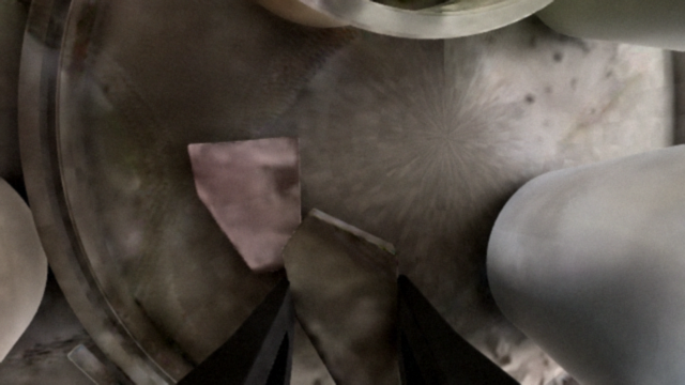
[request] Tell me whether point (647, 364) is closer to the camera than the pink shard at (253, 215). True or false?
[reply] True.
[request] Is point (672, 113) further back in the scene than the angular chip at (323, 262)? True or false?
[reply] True.
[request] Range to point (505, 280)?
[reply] Approximately 0.142 m.
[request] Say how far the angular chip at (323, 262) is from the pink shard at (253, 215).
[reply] Approximately 0.038 m.
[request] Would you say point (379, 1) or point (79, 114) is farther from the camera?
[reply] Point (79, 114).
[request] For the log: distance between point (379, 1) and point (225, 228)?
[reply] Approximately 0.085 m.
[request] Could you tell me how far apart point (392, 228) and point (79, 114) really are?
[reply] Approximately 0.110 m.
